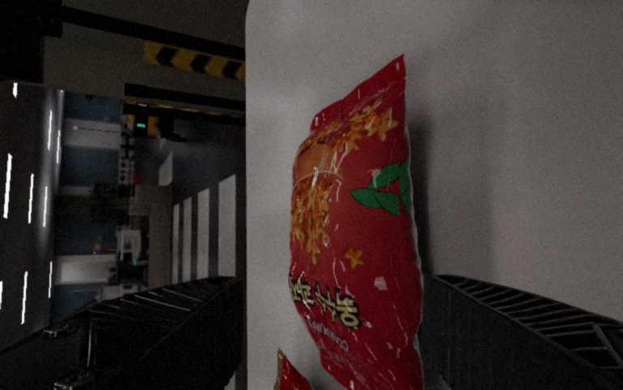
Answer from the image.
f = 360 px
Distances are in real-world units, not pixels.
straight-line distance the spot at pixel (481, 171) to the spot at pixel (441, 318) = 14.4 cm
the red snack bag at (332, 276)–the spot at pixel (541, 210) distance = 13.0 cm
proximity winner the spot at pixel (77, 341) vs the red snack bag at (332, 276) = the spot at pixel (77, 341)
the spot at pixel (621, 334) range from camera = 7.0 cm
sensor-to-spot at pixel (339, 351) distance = 27.4 cm
